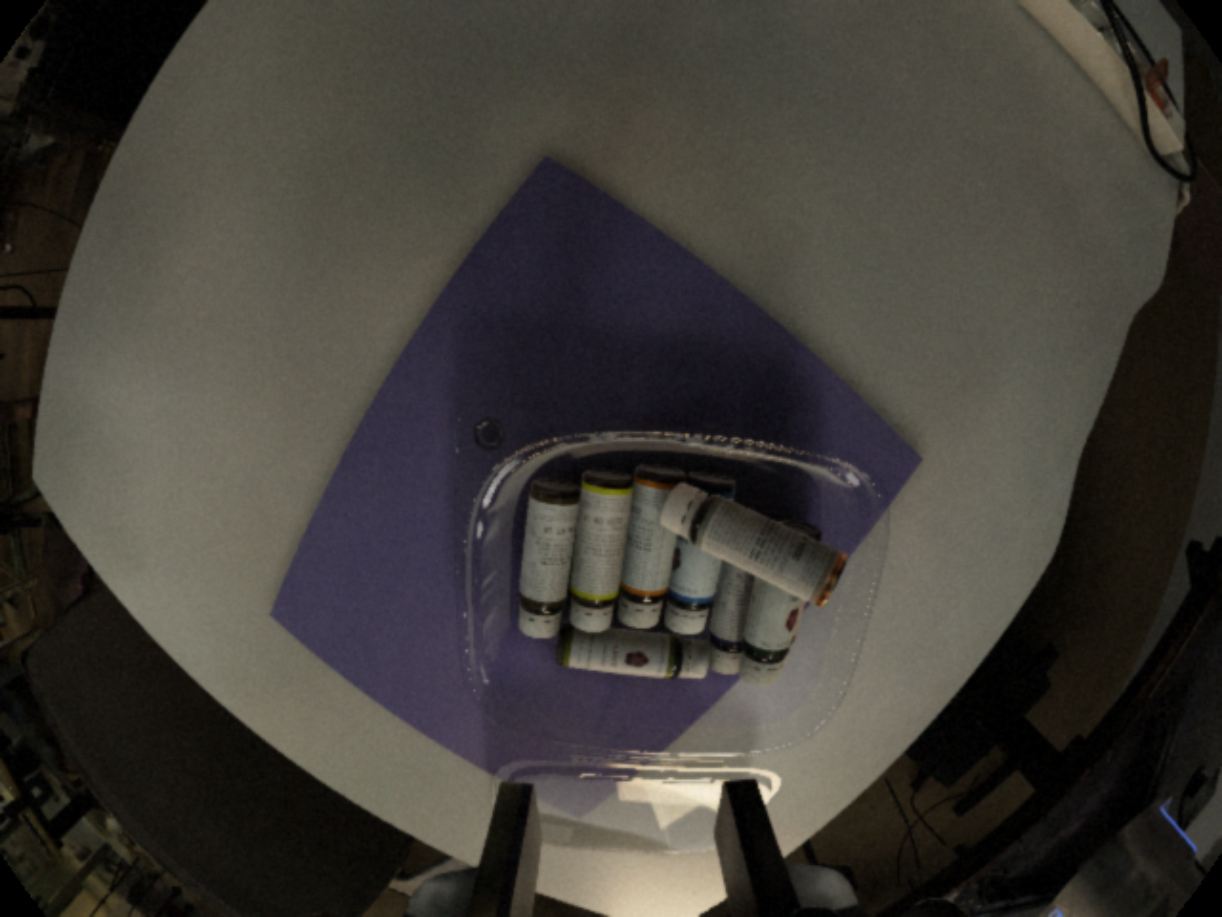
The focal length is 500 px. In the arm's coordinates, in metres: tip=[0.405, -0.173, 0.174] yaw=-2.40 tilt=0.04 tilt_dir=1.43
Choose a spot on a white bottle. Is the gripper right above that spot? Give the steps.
White bottle: pixel (632, 658)
Going straight down, the gripper lands at: (628, 576)
Gap right in the image ≈ 0.003 m
Gap up in the image ≈ -0.044 m
Image right, in the arm's axes = (cos(yaw), sin(yaw)) = (cos(-2.40), sin(-2.40)) = (-0.737, -0.675)
Image up, in the arm's axes = (-sin(yaw), cos(yaw)) = (0.675, -0.737)
Move = gap right × image right + gap up × image up = 0.003 × (-0.737, -0.675) + (-0.044) × (0.675, -0.737) = (-0.032, 0.030) m
Goal = tip + move = (0.405, -0.173) + (-0.032, 0.030) = (0.373, -0.143) m
Distance to move = √((-0.032)² + 0.030²) = 0.044 m
Lined up (within 0.02 m)? 0.044 ≥ 0.02, so no
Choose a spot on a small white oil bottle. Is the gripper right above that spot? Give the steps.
Small white oil bottle: pixel (812, 570)
Going straight down, the gripper lands at: (628, 576)
Gap right in the image ≈ 0.071 m
Gap up in the image ≈ 0.022 m
Image right, in the arm's axes = (cos(yaw), sin(yaw)) = (cos(-2.40), sin(-2.40)) = (-0.737, -0.675)
Image up, in the arm's axes = (-sin(yaw), cos(yaw)) = (0.675, -0.737)
Move = gap right × image right + gap up × image up = 0.071 × (-0.737, -0.675) + 0.022 × (0.675, -0.737) = (-0.037, -0.064) m
Goal = tip + move = (0.405, -0.173) + (-0.037, -0.064) = (0.368, -0.237) m
Distance to move = √((-0.037)² + (-0.064)²) = 0.074 m
Lined up (within 0.02 m)? 0.074 ≥ 0.02, so no
